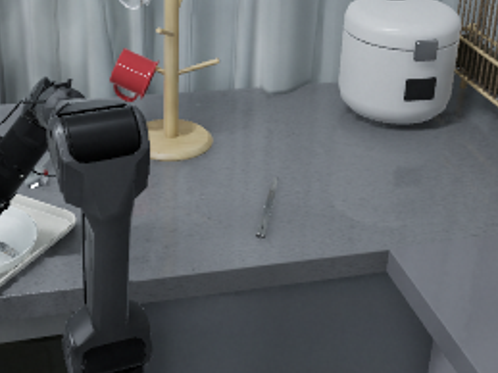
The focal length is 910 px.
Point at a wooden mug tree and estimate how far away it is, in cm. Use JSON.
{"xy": [177, 139], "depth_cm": 162.7}
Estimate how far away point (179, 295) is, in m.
1.293
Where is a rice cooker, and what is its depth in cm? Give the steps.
Position in the image: (404, 43)
Endpoints: (342, 51), (455, 63)
Apparent size = √((455 - 342)² + (63 - 51)²) = 114 px
Physical size ≈ 21.1 cm
Depth = focal length · physical size / apparent size = 910 · 21.1 / 114 = 168.4 cm
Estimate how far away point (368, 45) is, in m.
1.665
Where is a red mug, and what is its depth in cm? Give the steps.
Position in the image: (135, 77)
Endpoints: (113, 68), (149, 83)
Apparent size = √((149 - 113)² + (83 - 68)²) = 39 px
Physical size ≈ 6.7 cm
Depth = focal length · physical size / apparent size = 910 · 6.7 / 39 = 156.3 cm
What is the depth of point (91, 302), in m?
1.029
